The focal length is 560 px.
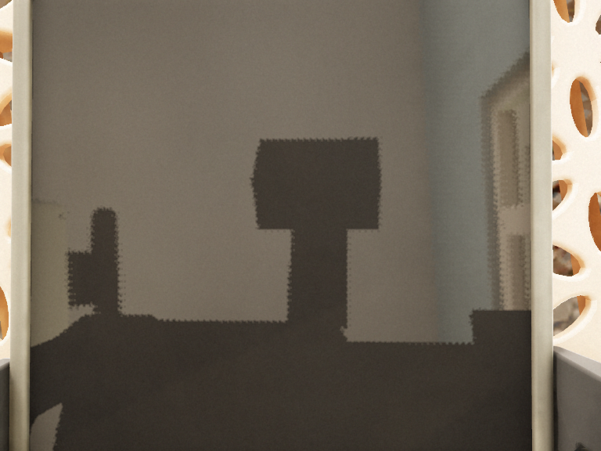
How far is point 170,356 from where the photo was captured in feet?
0.264

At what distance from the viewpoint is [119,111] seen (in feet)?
0.267

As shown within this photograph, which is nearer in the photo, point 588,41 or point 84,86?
point 84,86

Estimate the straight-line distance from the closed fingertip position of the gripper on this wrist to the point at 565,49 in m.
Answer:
0.101

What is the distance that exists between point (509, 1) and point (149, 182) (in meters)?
0.057

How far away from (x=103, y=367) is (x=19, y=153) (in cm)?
3.3

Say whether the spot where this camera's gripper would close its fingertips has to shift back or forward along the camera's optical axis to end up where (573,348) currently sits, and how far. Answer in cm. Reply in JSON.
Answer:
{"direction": "forward", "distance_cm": 4.1}

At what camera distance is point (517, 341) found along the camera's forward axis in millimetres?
79

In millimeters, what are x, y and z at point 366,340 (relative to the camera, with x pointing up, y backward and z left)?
(-16, -79, -9)

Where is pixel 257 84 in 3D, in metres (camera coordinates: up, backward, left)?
(0.020, -0.081, 0.006)

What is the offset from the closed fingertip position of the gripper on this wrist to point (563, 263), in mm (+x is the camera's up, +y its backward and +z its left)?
(8, -172, -125)

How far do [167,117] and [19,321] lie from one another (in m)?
0.036

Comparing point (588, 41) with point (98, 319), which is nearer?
point (98, 319)

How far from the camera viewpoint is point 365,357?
0.260 ft

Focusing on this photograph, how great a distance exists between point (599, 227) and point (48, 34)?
0.401 feet

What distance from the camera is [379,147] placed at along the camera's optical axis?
0.080 m

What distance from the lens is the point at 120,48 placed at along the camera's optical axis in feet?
0.267

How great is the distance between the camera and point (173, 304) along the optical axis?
81 mm

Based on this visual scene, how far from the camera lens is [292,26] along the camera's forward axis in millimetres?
81

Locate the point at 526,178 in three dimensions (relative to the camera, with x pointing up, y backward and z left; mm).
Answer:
(7, -79, -32)

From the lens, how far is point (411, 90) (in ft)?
0.261

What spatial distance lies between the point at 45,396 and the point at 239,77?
2.11 inches

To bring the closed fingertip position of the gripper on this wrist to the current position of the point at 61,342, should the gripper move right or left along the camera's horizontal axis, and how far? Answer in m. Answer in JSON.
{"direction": "left", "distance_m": 0.031}

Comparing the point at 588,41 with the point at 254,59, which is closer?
the point at 254,59
